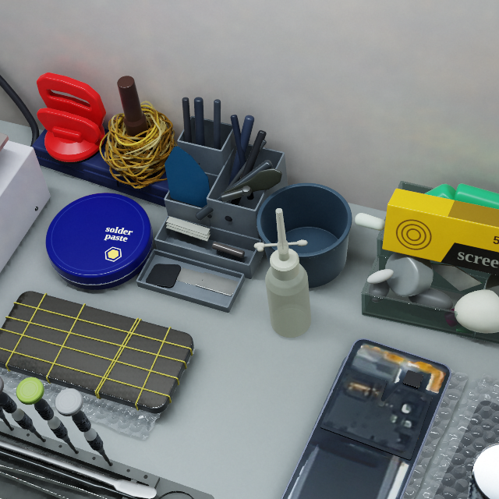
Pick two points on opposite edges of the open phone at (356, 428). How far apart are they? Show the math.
Real size: about 8.0 cm
Edges: (320, 414), (421, 455)
Apparent size = sqrt((421 - 320)^2 + (455 - 414)^2) = 109 px
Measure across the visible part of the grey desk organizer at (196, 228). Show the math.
Real size: about 15.4 cm
Edges: (191, 302), (239, 124)
Apparent size = sqrt((239 - 191)^2 + (302 - 124)^2) = 184 px
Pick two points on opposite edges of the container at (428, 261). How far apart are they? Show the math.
Real size: about 11.7 cm
Edges: (440, 331), (471, 186)
Apparent size = sqrt((471 - 440)^2 + (331 - 186)^2) = 148 px
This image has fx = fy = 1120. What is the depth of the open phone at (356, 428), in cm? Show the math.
Distance from the camera = focal length * real size / apparent size = 1120 * 8.0 / 109 = 82.2 cm
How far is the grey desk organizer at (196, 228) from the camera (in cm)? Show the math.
Distance from the camera = focal length * real size / apparent size = 1120 * 15.4 / 184 = 93.7 cm
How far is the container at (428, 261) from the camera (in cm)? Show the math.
Distance from the camera = focal length * real size / apparent size = 1120 * 11.7 / 148 = 88.5 cm
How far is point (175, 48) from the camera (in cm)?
93.3
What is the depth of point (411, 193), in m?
0.861
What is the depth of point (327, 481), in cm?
81.7
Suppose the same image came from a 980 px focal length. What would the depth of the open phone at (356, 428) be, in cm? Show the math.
Distance from the camera = focal length * real size / apparent size = 980 * 8.0 / 109 = 71.9 cm
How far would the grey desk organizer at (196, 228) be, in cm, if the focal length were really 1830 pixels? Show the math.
Distance from the camera = focal length * real size / apparent size = 1830 * 15.4 / 184 = 153.2 cm
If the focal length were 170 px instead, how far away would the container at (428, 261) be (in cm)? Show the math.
Distance from the camera = focal length * real size / apparent size = 170 * 11.7 / 148 = 13.4 cm
